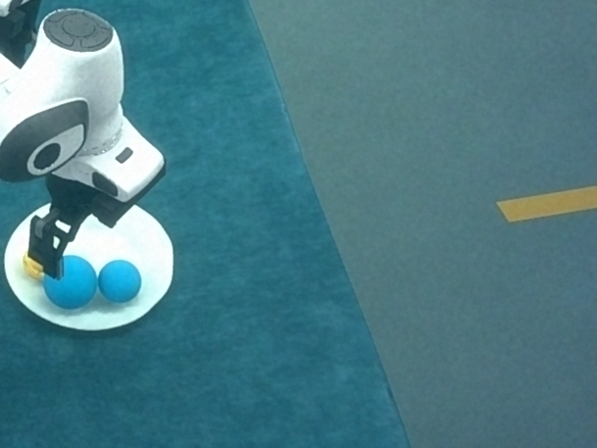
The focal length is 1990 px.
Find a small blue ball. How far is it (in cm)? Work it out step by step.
Location: (122, 283)
Opposite edges: (98, 280), (141, 280)
Span in pixels = 141 - 98 = 43 px
Actual span ≈ 5.0 cm
Depth = focal length · actual span / span in pixels = 1990 · 5.0 / 43 = 231.4 cm
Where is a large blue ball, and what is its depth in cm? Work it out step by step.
Location: (73, 298)
Opposite edges: (52, 302), (91, 263)
Span in pixels = √((91 - 52)² + (302 - 263)²) = 55 px
Actual span ≈ 6.2 cm
Depth = focal length · actual span / span in pixels = 1990 · 6.2 / 55 = 224.3 cm
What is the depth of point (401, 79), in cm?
353.2
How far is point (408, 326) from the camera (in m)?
3.155
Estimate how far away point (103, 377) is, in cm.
221.7
